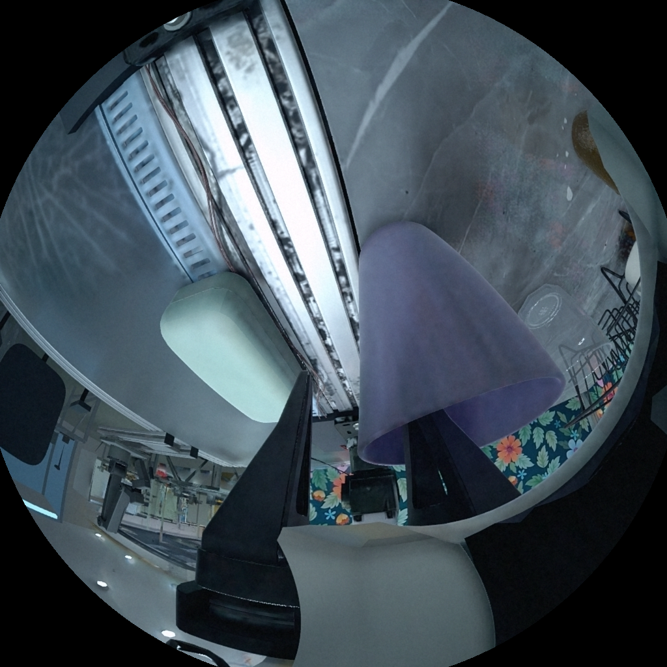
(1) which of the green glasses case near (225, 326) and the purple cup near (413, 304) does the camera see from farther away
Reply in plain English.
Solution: Between the green glasses case near (225, 326) and the purple cup near (413, 304), the greater distance from the camera belongs to the green glasses case.
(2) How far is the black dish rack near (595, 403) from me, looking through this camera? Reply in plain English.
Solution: The black dish rack near (595, 403) has a depth from the camera of 16.2 centimeters.
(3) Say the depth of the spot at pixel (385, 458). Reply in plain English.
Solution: The distance between the lens and the spot at pixel (385, 458) is 10.4 centimeters.
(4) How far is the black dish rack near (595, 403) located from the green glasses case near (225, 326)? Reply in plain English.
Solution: The actual distance between the black dish rack near (595, 403) and the green glasses case near (225, 326) is close to 39.5 centimeters.
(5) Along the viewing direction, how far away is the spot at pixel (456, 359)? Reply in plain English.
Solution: In this image, the depth of the spot at pixel (456, 359) is roughly 5.9 centimeters.
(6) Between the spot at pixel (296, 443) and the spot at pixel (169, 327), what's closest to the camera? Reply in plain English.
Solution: Of the spot at pixel (296, 443) and the spot at pixel (169, 327), the one in front from the camera's view is the spot at pixel (296, 443).
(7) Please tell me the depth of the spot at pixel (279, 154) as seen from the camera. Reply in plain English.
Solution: Seen from the camera, the spot at pixel (279, 154) lies at a depth of 10.8 centimeters.
